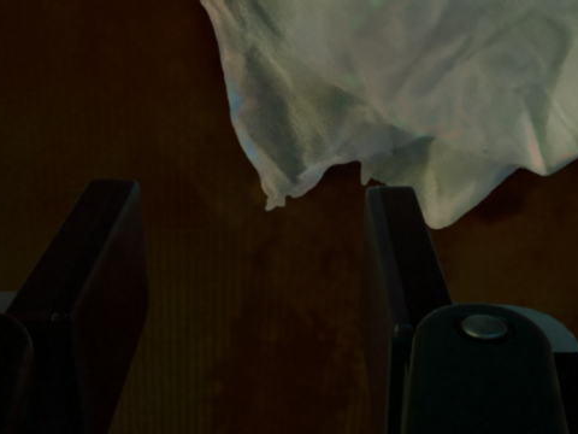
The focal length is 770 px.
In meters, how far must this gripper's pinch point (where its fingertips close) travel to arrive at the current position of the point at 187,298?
0.126

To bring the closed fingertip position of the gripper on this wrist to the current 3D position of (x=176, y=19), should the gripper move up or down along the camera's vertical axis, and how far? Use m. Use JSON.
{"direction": "up", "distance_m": 0.055}

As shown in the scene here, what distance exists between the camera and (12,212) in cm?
21.6

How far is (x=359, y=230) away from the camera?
0.232 metres

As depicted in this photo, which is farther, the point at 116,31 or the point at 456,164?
the point at 456,164

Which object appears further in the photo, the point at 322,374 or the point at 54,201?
the point at 322,374

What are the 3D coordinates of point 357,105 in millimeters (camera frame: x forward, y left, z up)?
(208, -18, 30)

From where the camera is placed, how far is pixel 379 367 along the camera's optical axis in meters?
0.088

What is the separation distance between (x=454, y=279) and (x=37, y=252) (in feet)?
0.417

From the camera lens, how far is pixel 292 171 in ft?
0.714

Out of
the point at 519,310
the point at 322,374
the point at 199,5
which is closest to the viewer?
the point at 519,310

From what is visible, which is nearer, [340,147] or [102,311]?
[102,311]

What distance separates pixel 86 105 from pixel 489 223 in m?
0.124

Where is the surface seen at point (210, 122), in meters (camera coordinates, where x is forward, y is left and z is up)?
(0.212, 0.022, 0.026)

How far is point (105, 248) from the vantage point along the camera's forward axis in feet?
0.296

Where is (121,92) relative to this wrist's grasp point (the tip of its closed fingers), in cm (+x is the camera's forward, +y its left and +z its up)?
(9.1, 3.9, 3.8)

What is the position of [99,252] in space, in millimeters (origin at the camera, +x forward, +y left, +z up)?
(88, 22, -4)

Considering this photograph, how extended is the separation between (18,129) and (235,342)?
0.303 ft

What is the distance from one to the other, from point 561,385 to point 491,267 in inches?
7.04

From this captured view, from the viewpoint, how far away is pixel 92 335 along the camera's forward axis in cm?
8.5

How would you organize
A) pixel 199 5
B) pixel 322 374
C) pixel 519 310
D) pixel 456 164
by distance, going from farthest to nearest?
pixel 322 374 → pixel 456 164 → pixel 199 5 → pixel 519 310

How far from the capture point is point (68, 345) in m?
0.077

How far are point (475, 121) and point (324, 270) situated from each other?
0.064 m

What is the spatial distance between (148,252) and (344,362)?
7.5 cm

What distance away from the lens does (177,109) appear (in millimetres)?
209

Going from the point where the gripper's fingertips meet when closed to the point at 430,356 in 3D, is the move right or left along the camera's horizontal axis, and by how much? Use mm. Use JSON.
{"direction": "right", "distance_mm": 17}

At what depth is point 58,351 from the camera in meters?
0.077
